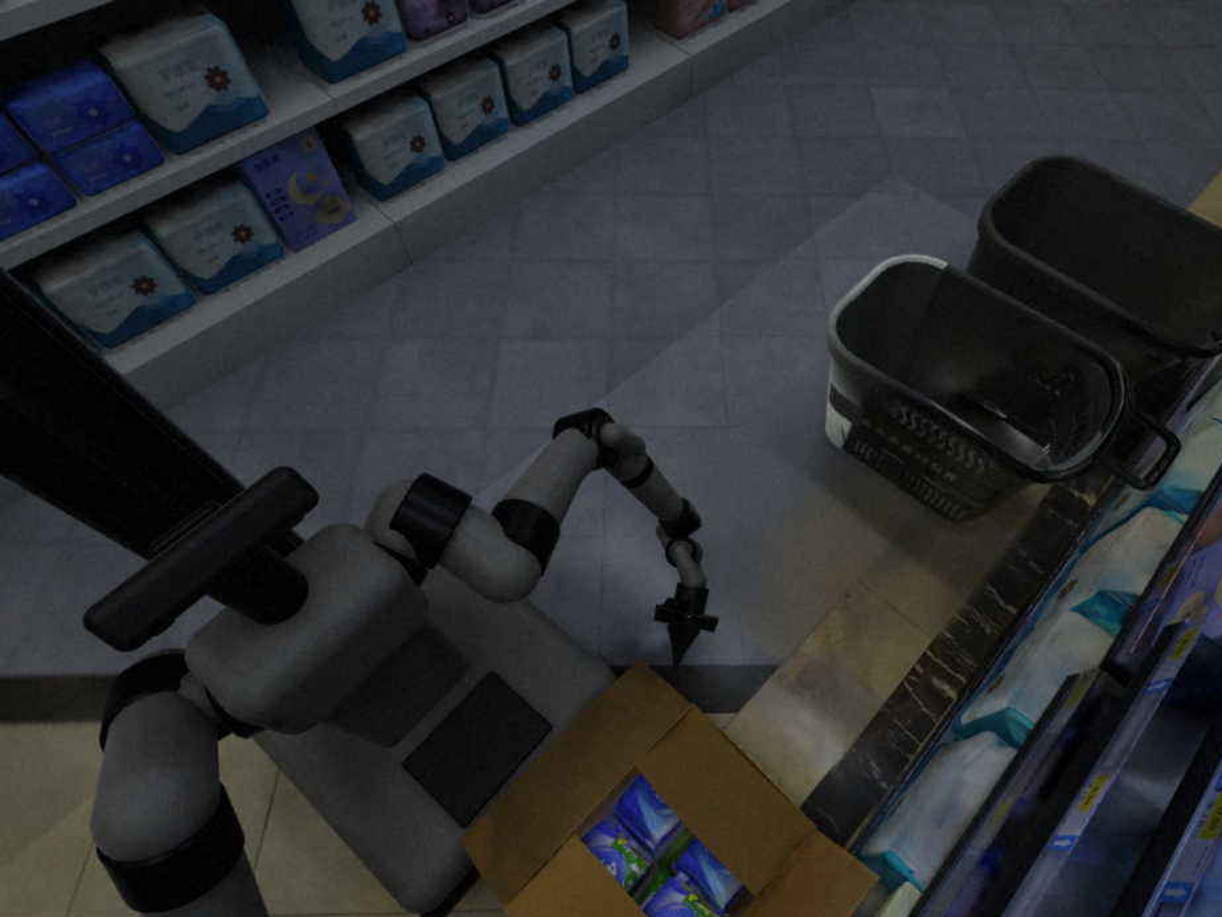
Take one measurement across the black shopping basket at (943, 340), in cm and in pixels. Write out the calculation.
True size: about 55.7 cm
Opposite edges: (837, 304), (1081, 475)
Size in the image = sqrt((1081 - 837)^2 + (475 - 304)^2) = 298 px
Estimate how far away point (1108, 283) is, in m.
1.658
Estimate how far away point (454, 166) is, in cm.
188.5
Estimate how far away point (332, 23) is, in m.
1.441
